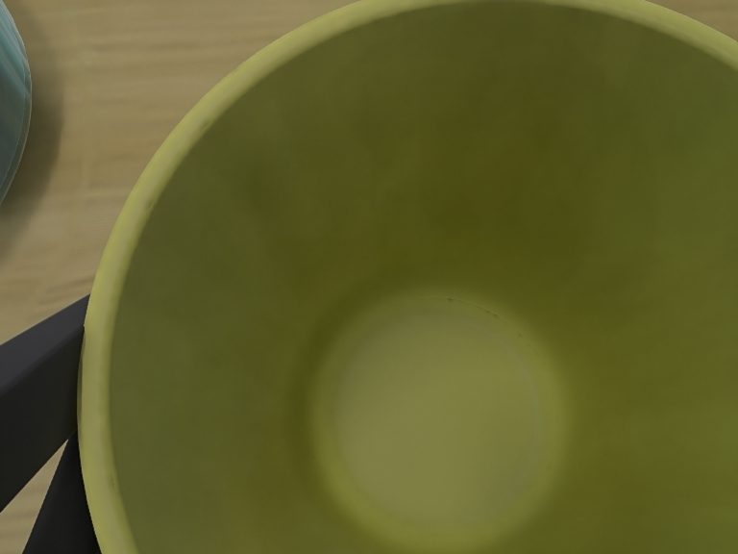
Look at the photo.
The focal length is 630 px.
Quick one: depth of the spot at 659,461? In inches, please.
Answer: 4.4 in.
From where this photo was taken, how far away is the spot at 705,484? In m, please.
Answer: 0.097 m.
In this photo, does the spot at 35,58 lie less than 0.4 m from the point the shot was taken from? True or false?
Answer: True.
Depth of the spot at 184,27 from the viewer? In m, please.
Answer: 0.275 m.
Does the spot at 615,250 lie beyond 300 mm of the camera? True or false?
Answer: False.
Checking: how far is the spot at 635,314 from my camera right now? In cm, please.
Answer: 11.9 cm.
